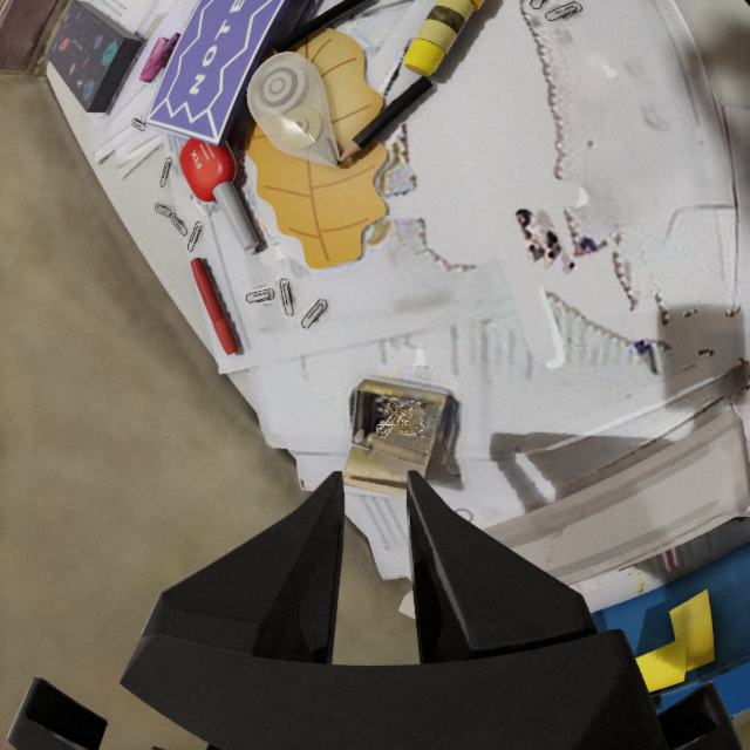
The correction fluid bottle at column 202, row 159 lies roughly 20.6 cm from the fingertips.
The lateral shift required before the jaws line up with the short black pencil at column 413, row 96 is 1.7 cm to the right.
The lateral and vertical move bringing the gripper in line with the translucent correction tape is 4.0 cm to the left and 13.8 cm up.
Laterally, the dark patterned pencil case at column 103, row 69 lies away from the gripper tips by 21.9 cm to the left.
